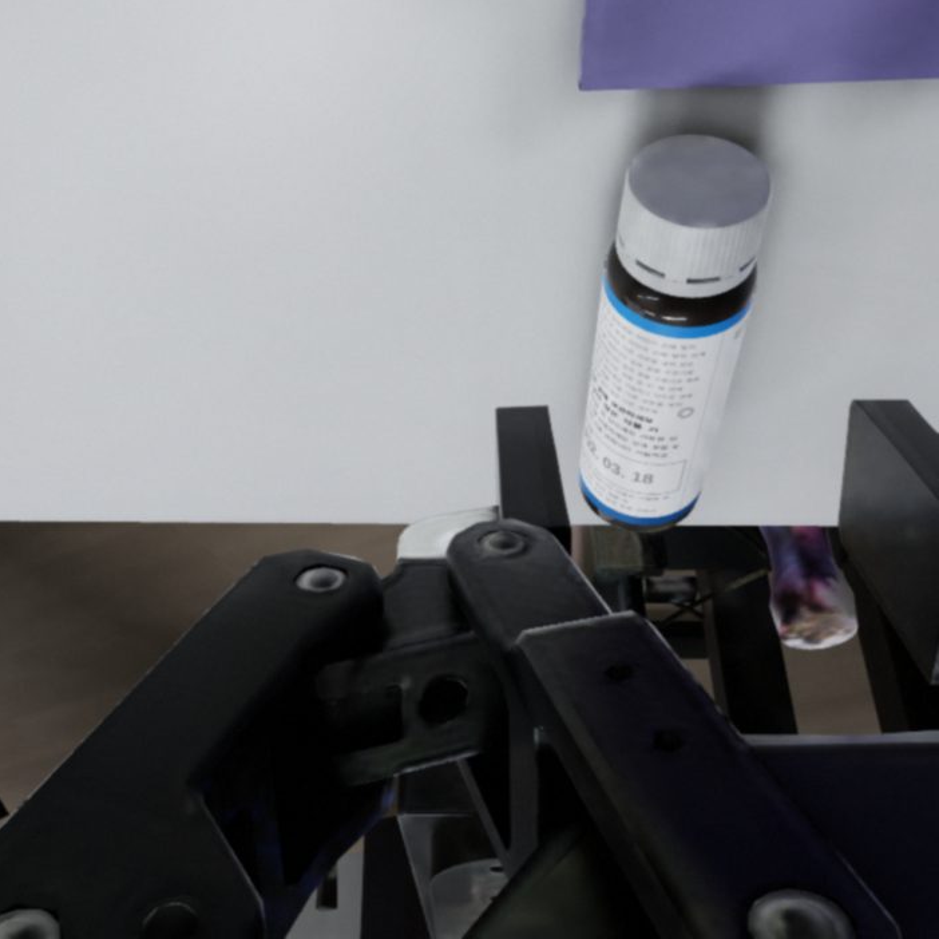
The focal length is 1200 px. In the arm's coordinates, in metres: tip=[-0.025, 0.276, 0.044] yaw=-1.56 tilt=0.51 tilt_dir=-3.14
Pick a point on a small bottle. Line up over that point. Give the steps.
Small bottle: pixel (664, 440)
Spot straight below the gripper: (671, 335)
Gap right in the picture ≈ 0.002 m
Gap up in the picture ≈ -0.027 m
Picture right, in the arm's axes = (cos(yaw), sin(yaw)) = (cos(-1.56), sin(-1.56)) = (0.011, -1.000)
Picture up, in the arm's axes = (-sin(yaw), cos(yaw)) = (1.000, 0.011)
Move = gap right × picture right + gap up × picture up = 0.002 × (0.011, -1.000) + (-0.027) × (1.000, 0.011) = (-0.027, -0.002) m
Goal = tip + move = (-0.025, 0.276) + (-0.027, -0.002) = (-0.052, 0.274) m
Length of the move = √((-0.027)² + (-0.002)²) = 0.027 m
Lined up before the move (within 0.02 m)? 0.027 ≥ 0.02, so no
